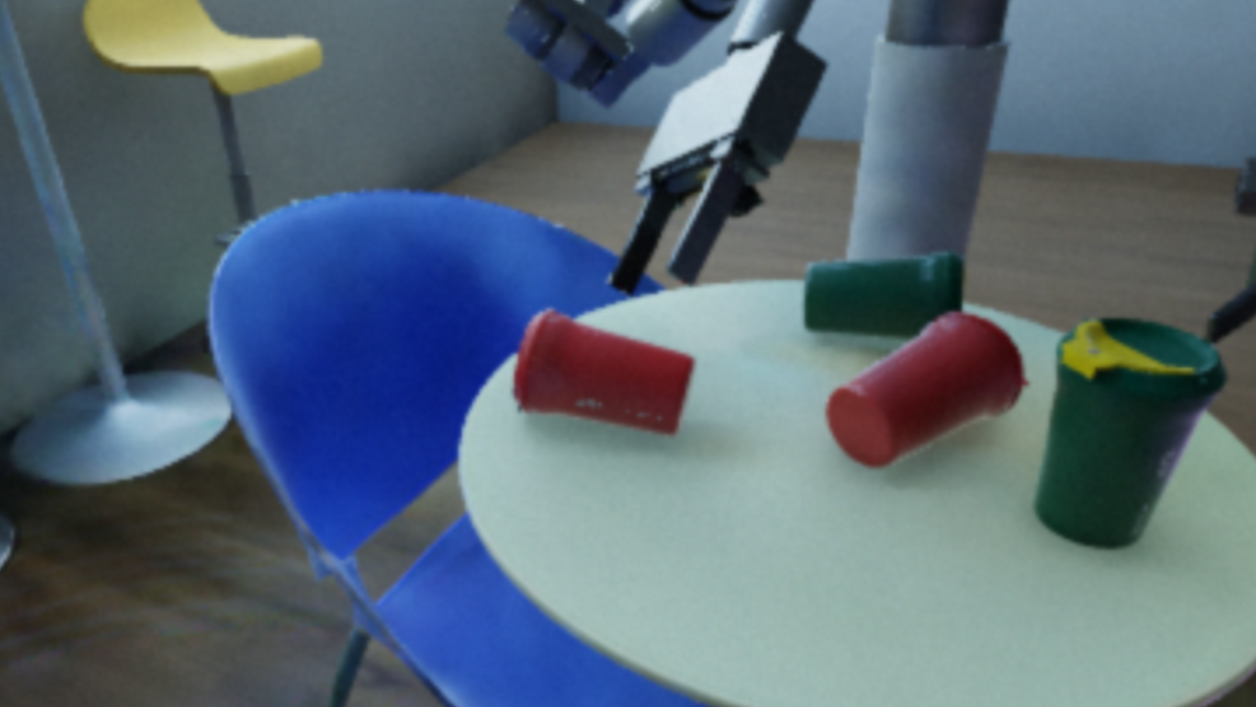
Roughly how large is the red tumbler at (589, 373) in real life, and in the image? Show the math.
Real size ≈ 12.5 cm
Opposite edges: (532, 359), (688, 398)
Size in pixels = √((688 - 532)² + (398 - 359)²) = 161 px
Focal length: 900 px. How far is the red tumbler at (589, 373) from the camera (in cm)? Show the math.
Distance from the camera = focal length × real size / size in pixels = 900 × 12.5 / 161 = 69.9 cm
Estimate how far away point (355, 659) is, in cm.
99.1
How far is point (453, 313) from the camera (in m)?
1.097
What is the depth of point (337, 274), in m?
1.005
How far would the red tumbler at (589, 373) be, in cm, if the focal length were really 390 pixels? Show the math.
Distance from the camera = focal length × real size / size in pixels = 390 × 12.5 / 161 = 30.3 cm
